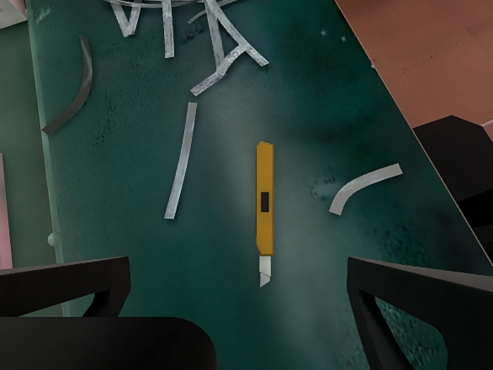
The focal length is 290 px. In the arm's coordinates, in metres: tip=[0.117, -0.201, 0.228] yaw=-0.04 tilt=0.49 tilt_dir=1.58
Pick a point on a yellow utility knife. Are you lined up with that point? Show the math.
Yellow utility knife: at (263, 214)
Where the gripper would land: (259, 270)
Offset right in the image ~ 0.004 m
Offset up in the image ~ 0.046 m
Image right, in the arm's axes = (cos(yaw), sin(yaw)) = (cos(-0.04), sin(-0.04)) = (0.999, -0.040)
Image up, in the arm's axes = (-sin(yaw), cos(yaw)) = (0.040, 0.999)
Move = offset right * image right + offset up * image up = 0.004 * (0.999, -0.040) + 0.046 * (0.040, 0.999) = (0.006, 0.046) m
New position = tip + move = (0.117, -0.201) + (0.006, 0.046) = (0.123, -0.155) m
Length of the move = sqrt(0.006**2 + 0.046**2) = 0.046 m
Lined up (within 0.02 m)? 0.046 >= 0.02, so no
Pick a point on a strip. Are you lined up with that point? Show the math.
Strip: at (210, 78)
Where the gripper would land: (259, 270)
Offset right in the image ~ -0.055 m
Offset up in the image ~ 0.194 m
Image right, in the arm's axes = (cos(yaw), sin(yaw)) = (cos(-0.04), sin(-0.04)) = (0.999, -0.040)
Image up, in the arm's axes = (-sin(yaw), cos(yaw)) = (0.040, 0.999)
Move = offset right * image right + offset up * image up = -0.055 * (0.999, -0.040) + 0.194 * (0.040, 0.999) = (-0.047, 0.196) m
New position = tip + move = (0.117, -0.201) + (-0.047, 0.196) = (0.070, -0.005) m
Length of the move = sqrt((-0.047)**2 + 0.196**2) = 0.202 m
Lined up (within 0.02 m)? 0.202 >= 0.02, so no
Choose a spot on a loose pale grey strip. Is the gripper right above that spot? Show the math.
Loose pale grey strip: at (175, 198)
Where the gripper would land: (259, 270)
Offset right in the image ~ -0.078 m
Offset up in the image ~ 0.063 m
Image right, in the arm's axes = (cos(yaw), sin(yaw)) = (cos(-0.04), sin(-0.04)) = (0.999, -0.040)
Image up, in the arm's axes = (-sin(yaw), cos(yaw)) = (0.040, 0.999)
Move = offset right * image right + offset up * image up = -0.078 * (0.999, -0.040) + 0.063 * (0.040, 0.999) = (-0.075, 0.066) m
New position = tip + move = (0.117, -0.201) + (-0.075, 0.066) = (0.042, -0.135) m
Length of the move = sqrt((-0.075)**2 + 0.066**2) = 0.100 m
Lined up (within 0.02 m)? 0.100 >= 0.02, so no
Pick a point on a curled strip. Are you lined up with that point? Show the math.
Curled strip: at (87, 50)
Where the gripper would land: (259, 270)
Offset right in the image ~ -0.193 m
Offset up in the image ~ 0.228 m
Image right, in the arm's axes = (cos(yaw), sin(yaw)) = (cos(-0.04), sin(-0.04)) = (0.999, -0.040)
Image up, in the arm's axes = (-sin(yaw), cos(yaw)) = (0.040, 0.999)
Move = offset right * image right + offset up * image up = -0.193 * (0.999, -0.040) + 0.228 * (0.040, 0.999) = (-0.184, 0.235) m
New position = tip + move = (0.117, -0.201) + (-0.184, 0.235) = (-0.067, 0.034) m
Length of the move = sqrt((-0.184)**2 + 0.235**2) = 0.298 m
Lined up (within 0.02 m)? 0.298 >= 0.02, so no
